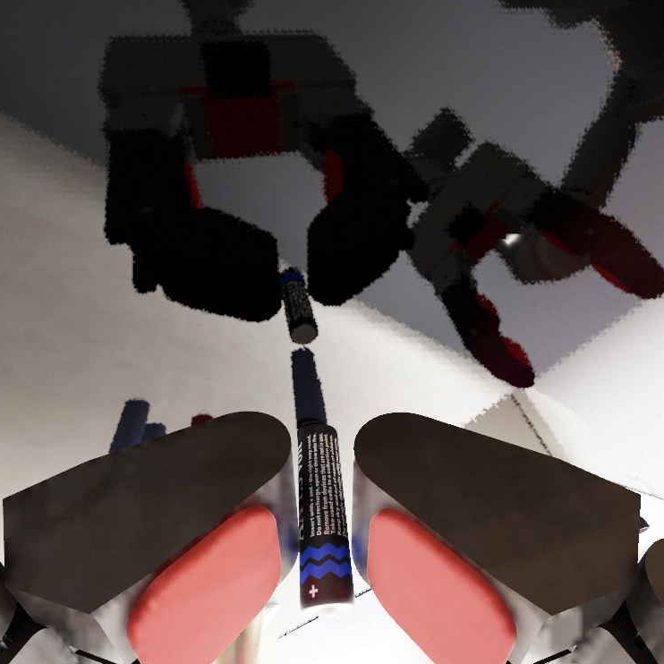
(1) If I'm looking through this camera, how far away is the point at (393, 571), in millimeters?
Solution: 75
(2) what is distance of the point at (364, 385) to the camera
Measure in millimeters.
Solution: 151
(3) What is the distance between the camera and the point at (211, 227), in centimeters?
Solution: 9.6
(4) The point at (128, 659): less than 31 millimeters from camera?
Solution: No.
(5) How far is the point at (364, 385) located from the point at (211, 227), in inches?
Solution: 3.5
